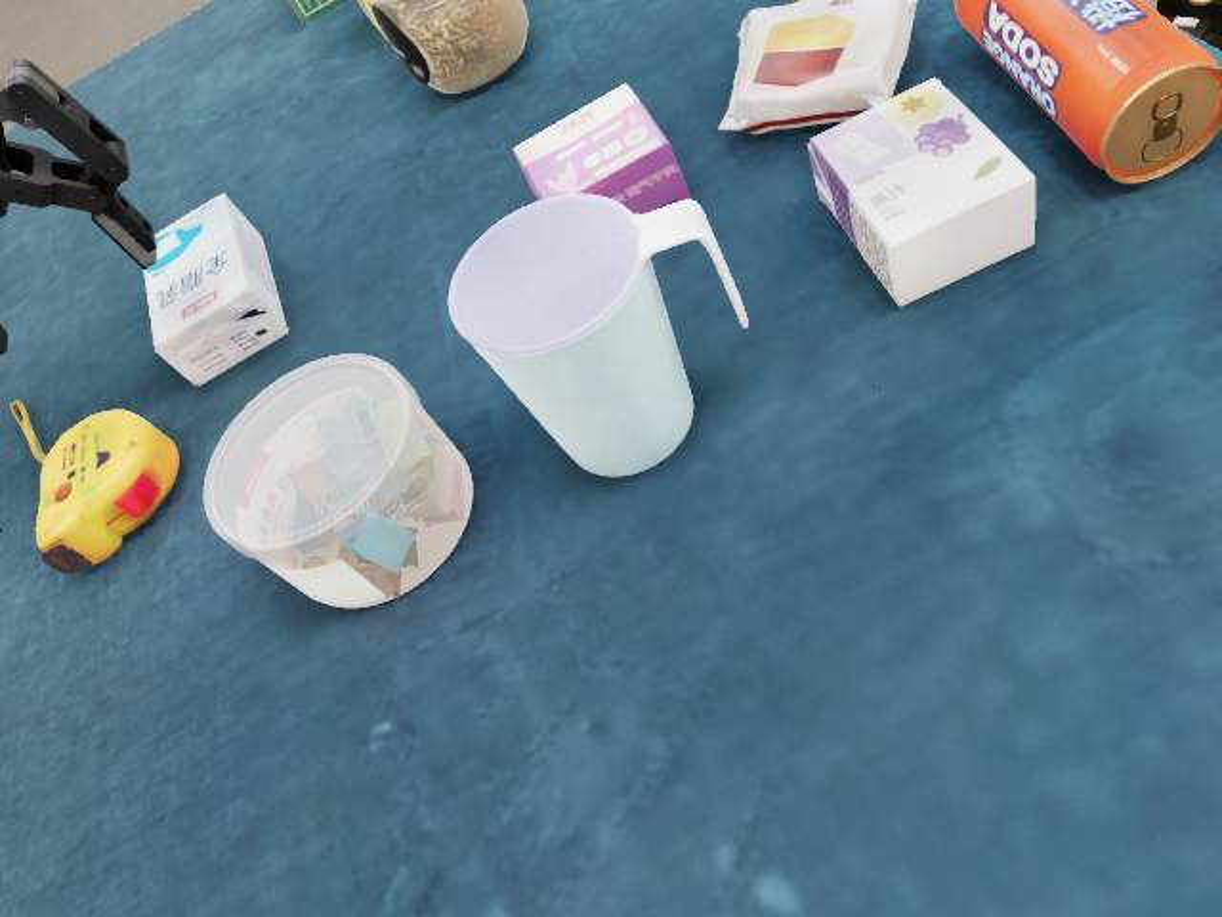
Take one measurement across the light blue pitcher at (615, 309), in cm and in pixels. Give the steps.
Actual size ≈ 10.9 cm
Endpoints: (524, 206), (692, 396)
Size in the image = √((692 − 524)² + (396 − 206)²) = 254 px
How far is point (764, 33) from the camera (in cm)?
52.9
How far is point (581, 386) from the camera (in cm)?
37.5
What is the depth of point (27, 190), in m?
0.443
